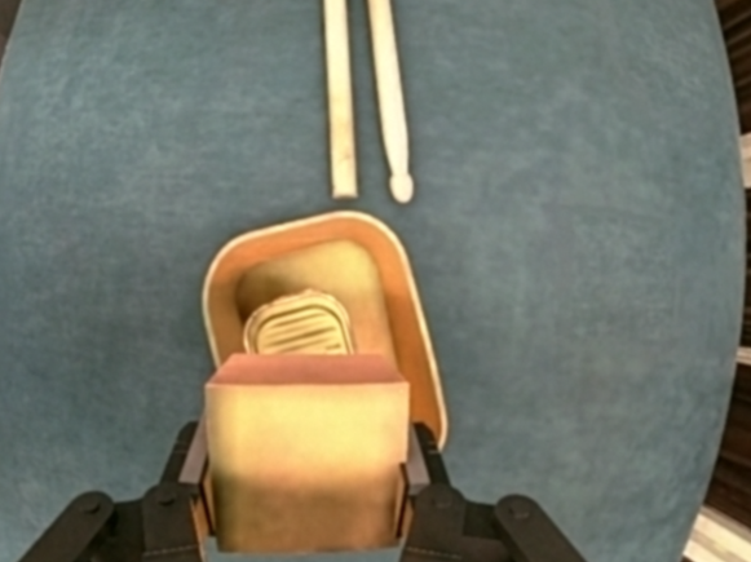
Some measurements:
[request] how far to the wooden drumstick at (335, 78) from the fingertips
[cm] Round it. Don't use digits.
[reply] Twenty-four centimetres
